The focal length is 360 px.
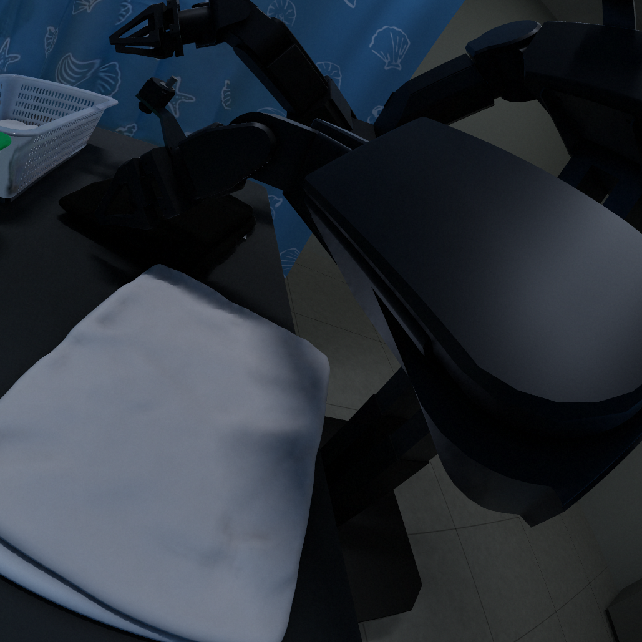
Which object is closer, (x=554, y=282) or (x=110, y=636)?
(x=554, y=282)

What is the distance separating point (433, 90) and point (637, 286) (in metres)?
0.540

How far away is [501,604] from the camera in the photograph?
1052 millimetres

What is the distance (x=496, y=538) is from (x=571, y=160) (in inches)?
65.17

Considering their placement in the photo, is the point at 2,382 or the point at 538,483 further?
the point at 2,382

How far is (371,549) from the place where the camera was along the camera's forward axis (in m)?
0.766

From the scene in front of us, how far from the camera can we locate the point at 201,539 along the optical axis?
163mm

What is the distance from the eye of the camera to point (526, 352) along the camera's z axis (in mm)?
77

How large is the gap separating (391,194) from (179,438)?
0.608 feet

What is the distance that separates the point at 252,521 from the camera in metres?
0.193

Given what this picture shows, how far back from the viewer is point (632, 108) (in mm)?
224

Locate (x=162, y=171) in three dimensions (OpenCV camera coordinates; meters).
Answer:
(-0.136, -0.131, 0.275)

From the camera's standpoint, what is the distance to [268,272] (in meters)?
0.500

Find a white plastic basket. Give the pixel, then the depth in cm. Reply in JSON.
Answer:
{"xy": [65, 131], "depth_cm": 36.1}

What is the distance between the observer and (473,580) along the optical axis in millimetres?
1107

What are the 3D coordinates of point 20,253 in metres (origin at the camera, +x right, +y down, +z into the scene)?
(-0.302, -0.073, 0.271)

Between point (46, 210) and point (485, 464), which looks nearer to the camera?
point (485, 464)

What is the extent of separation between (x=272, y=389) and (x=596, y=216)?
0.252m
